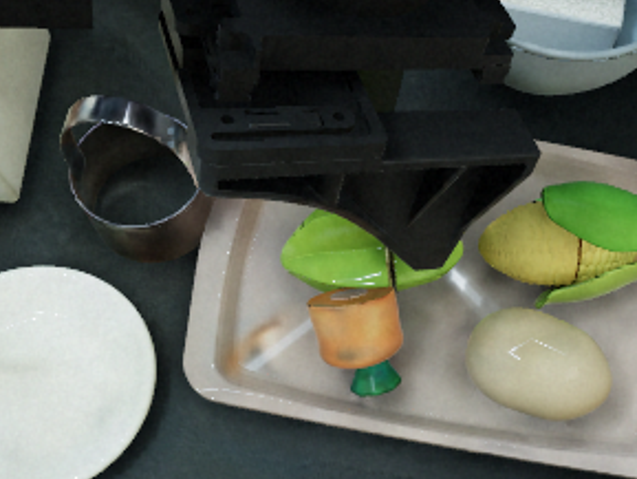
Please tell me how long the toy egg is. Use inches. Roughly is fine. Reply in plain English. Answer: Along its longest axis, the toy egg measures 2 inches.
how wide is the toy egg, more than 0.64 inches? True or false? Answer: True.
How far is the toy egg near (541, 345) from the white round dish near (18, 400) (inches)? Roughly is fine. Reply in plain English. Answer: The segment joining the toy egg near (541, 345) and the white round dish near (18, 400) has a length of 8 inches.
